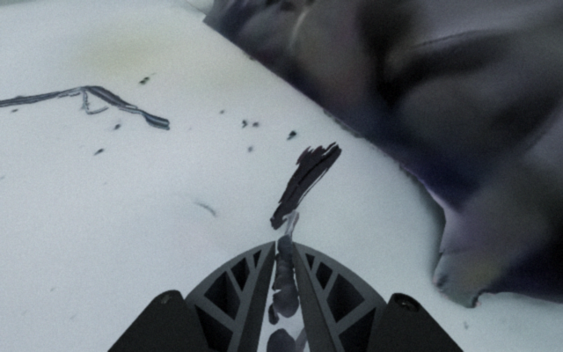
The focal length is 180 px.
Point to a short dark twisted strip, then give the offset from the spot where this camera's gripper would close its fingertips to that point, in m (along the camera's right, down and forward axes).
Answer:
(297, 188), offset (0.011, -0.042, 0.025)

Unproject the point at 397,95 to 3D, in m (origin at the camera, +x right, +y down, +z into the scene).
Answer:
(0.133, -0.093, 0.204)

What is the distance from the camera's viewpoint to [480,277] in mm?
136

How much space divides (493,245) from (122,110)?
0.43 meters

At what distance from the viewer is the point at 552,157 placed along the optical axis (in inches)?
4.84

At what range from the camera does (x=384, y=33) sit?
0.710 feet

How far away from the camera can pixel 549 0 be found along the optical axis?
0.792 ft

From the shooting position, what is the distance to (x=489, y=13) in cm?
22.1

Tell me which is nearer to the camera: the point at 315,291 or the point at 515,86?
the point at 315,291

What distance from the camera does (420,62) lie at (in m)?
0.20

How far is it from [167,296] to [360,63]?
0.28 m

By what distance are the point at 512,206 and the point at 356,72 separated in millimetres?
197

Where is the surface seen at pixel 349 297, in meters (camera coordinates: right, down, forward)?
(0.026, 0.046, 0.066)

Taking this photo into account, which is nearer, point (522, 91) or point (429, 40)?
point (522, 91)

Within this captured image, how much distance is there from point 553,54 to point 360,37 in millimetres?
186

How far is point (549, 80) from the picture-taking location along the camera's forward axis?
14.9cm

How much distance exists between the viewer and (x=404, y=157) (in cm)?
20.6

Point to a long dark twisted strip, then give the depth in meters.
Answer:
(149, 121), 0.245 meters

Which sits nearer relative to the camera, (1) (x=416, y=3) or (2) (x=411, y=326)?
(2) (x=411, y=326)
